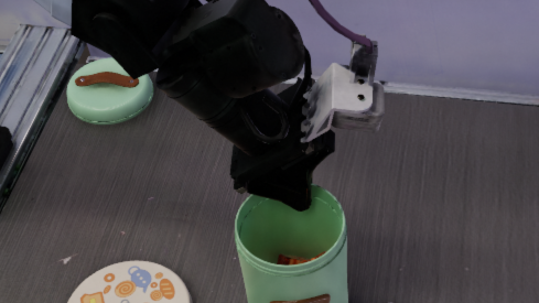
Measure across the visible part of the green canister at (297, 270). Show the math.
True size ~ 10.2 cm
Edges: (243, 280), (347, 261)
Size in the image = sqrt((347 - 243)**2 + (280 - 261)**2) = 106 px
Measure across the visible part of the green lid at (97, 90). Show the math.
True size ~ 10.9 cm
Edges: (67, 90), (152, 90)
Size in the image = 152 - 67 = 85 px
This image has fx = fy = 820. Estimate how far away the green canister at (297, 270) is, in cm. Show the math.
Depth = focal length * true size / size in the image = 820 * 10.2 / 106 = 78.9 cm
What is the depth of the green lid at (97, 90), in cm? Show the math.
Depth = focal length * true size / size in the image = 820 * 10.9 / 85 = 105.2 cm
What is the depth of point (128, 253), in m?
0.933
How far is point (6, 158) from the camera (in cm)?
102.4
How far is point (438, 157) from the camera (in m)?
1.023
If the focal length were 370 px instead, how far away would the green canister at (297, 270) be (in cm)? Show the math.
Depth = focal length * true size / size in the image = 370 * 10.2 / 106 = 35.6 cm
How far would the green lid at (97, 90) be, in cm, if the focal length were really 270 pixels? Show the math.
Depth = focal length * true size / size in the image = 270 * 10.9 / 85 = 34.6 cm
